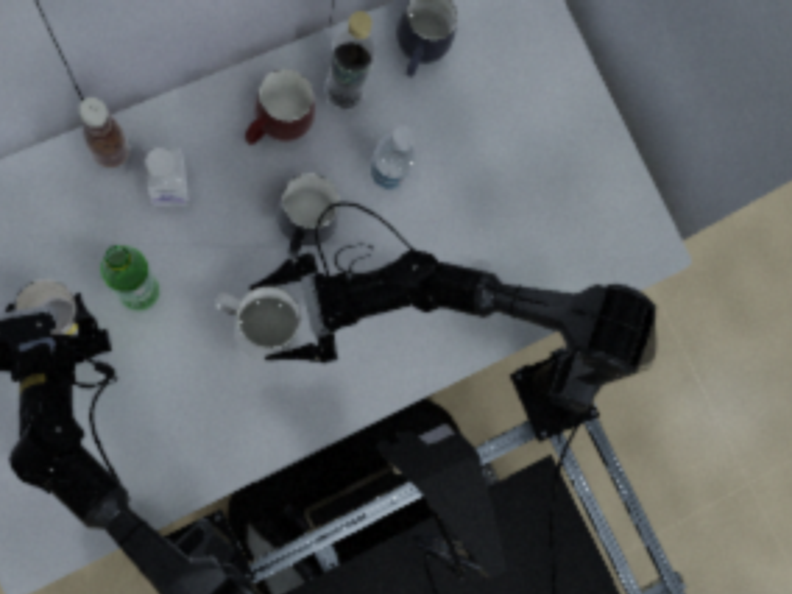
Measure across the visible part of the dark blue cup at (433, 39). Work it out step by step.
Real size: about 9.2 cm
Edge pixels: (396, 39), (454, 39)
Size in pixels = 454 - 396 = 58 px
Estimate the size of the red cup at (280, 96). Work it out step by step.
Real size: about 10.6 cm
Edge pixels: (280, 70), (280, 142)
Size in pixels = 142 - 70 = 72 px
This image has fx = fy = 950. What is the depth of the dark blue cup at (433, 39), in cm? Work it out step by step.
Depth = focal length * real size / size in pixels = 950 * 9.2 / 58 = 150.7 cm
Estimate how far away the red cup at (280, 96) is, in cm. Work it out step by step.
Depth = focal length * real size / size in pixels = 950 * 10.6 / 72 = 139.9 cm
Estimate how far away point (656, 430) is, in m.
2.303
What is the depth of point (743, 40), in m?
1.271
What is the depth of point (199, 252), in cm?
143.7
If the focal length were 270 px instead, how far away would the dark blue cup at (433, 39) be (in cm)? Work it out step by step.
Depth = focal length * real size / size in pixels = 270 * 9.2 / 58 = 42.8 cm
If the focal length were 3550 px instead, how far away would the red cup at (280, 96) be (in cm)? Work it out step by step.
Depth = focal length * real size / size in pixels = 3550 * 10.6 / 72 = 522.6 cm
